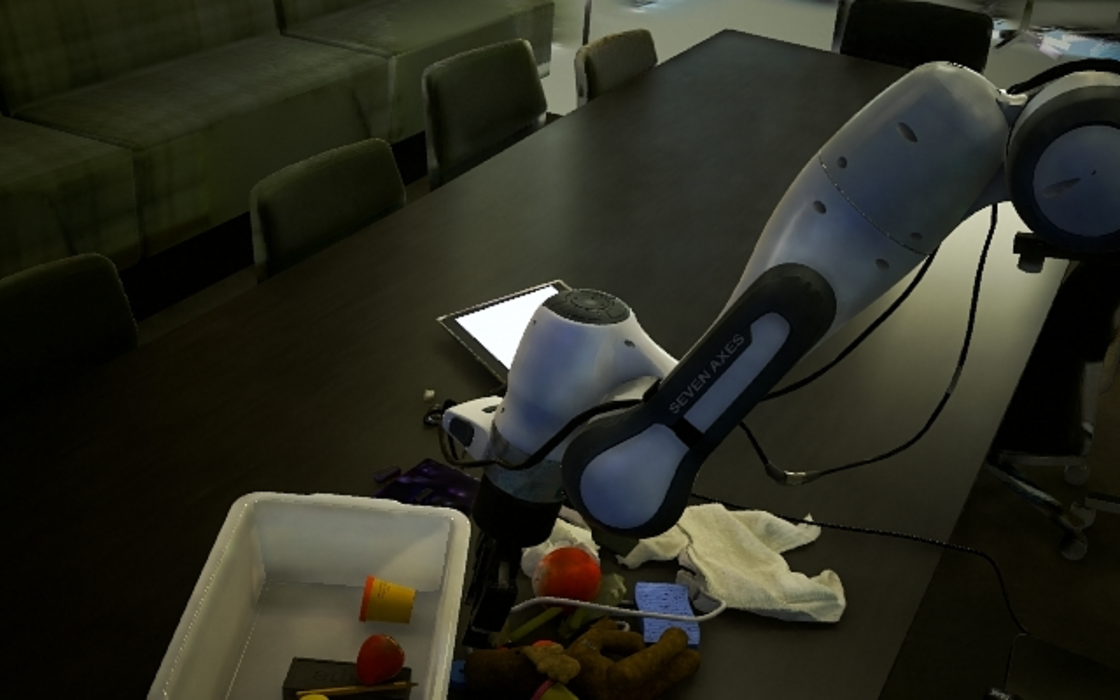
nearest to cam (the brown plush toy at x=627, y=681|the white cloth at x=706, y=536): the brown plush toy
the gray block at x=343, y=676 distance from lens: 4.2 feet
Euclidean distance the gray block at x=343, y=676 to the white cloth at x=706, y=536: 1.6 feet
